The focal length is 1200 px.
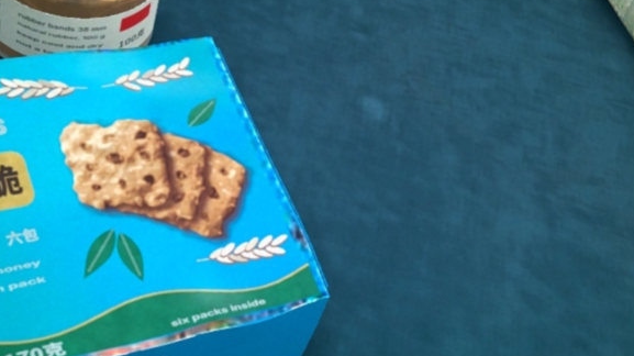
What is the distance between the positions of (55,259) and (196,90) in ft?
0.326

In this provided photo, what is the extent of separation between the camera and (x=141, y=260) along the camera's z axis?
0.433 metres

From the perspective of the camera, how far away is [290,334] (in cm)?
45.1

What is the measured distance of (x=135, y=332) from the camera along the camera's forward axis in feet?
1.357

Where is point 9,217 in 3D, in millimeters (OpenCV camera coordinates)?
(-110, 14, 428)

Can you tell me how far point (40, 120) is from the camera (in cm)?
45.5

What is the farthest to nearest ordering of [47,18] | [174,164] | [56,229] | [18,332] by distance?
[47,18]
[174,164]
[56,229]
[18,332]

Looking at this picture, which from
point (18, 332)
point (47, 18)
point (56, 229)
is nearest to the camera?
point (18, 332)

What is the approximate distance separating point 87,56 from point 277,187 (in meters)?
0.094

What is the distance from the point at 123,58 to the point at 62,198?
0.076m

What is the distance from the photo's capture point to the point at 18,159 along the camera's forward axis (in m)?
0.442

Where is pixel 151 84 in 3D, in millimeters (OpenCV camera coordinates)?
(-67, -38, 482)

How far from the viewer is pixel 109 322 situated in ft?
1.357

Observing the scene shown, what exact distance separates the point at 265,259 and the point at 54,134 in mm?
93

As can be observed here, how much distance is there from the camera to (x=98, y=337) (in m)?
0.408

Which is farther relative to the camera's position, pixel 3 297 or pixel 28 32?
pixel 28 32

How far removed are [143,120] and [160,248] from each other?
58 mm

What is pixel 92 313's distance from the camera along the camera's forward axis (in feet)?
1.358

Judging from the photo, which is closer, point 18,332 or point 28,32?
point 18,332

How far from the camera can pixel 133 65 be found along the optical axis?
0.486 m

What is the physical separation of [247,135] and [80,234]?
82 millimetres

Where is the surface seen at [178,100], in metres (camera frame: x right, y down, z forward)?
(-0.055, -0.031, 0.480)
